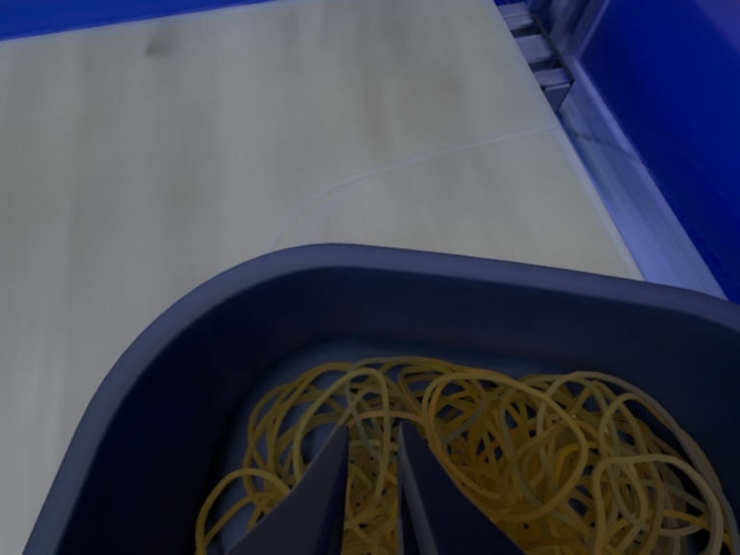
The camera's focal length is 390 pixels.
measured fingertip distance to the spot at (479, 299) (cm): 4.8
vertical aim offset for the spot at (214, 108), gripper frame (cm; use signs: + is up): 8.8
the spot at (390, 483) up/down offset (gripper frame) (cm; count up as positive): -2.3
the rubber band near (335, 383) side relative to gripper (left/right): left
